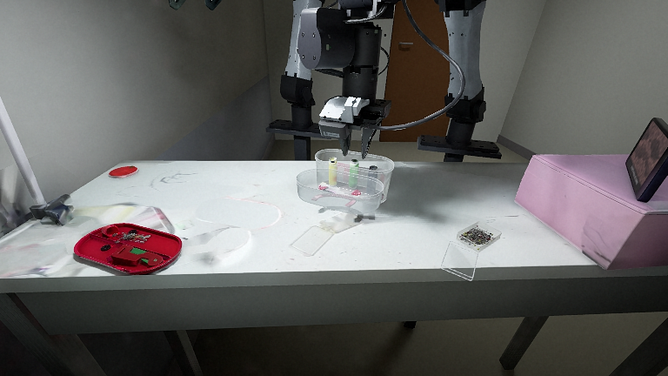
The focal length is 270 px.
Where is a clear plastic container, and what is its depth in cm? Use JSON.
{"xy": [339, 196], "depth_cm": 39.1}
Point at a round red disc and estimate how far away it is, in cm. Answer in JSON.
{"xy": [130, 170], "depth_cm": 56.3}
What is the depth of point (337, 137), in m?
0.392
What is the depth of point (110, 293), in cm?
36.3
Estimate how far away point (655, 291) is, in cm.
43.6
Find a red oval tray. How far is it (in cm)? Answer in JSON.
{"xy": [94, 245], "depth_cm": 36.6}
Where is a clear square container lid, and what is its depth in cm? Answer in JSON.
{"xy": [455, 264], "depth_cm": 35.8}
